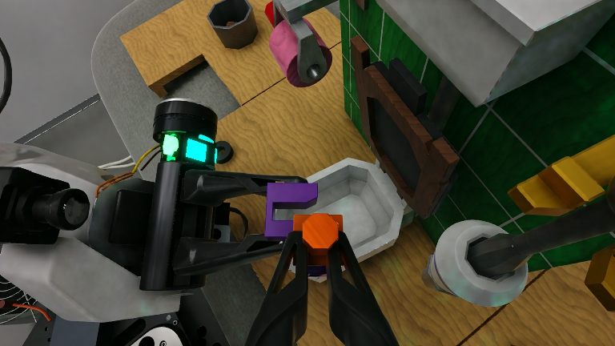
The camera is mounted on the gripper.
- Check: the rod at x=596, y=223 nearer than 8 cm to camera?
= Yep.
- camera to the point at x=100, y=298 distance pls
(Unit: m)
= 0.147
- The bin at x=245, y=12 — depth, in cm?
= 37.8
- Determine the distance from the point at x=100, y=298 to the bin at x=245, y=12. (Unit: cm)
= 35.5
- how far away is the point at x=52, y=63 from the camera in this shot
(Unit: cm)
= 68.3
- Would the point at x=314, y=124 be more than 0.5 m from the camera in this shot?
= Nope.
